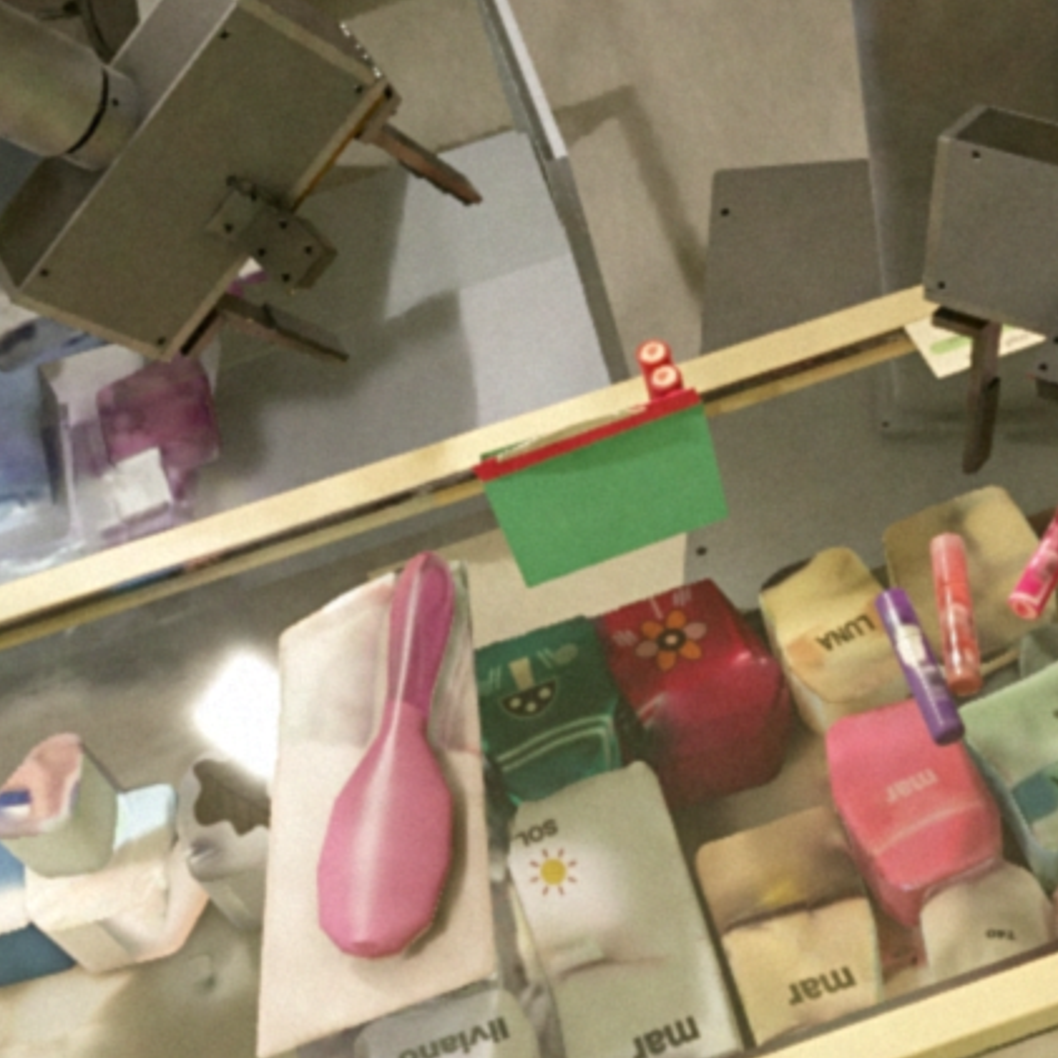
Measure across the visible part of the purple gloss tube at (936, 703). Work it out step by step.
Physical span ≈ 5.8 cm
Opposite edges: (907, 636), (953, 743)
Span in pixels = √((953 − 907)² + (743 − 636)²) = 116 px
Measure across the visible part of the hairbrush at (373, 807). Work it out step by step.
Physical span ≈ 11.0 cm
Opposite edges: (271, 803), (484, 812)
Span in pixels = √((484 − 271)² + (812 − 803)²) = 213 px
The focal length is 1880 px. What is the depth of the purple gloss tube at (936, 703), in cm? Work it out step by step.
Distance = focal length × physical span ÷ span in pixels = 1880 × 5.8 ÷ 116 = 94.0 cm
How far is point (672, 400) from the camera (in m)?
0.904
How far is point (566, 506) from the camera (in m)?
0.946
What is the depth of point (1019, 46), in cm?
129.7
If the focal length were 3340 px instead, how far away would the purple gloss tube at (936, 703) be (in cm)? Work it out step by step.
Distance = focal length × physical span ÷ span in pixels = 3340 × 5.8 ÷ 116 = 167.0 cm
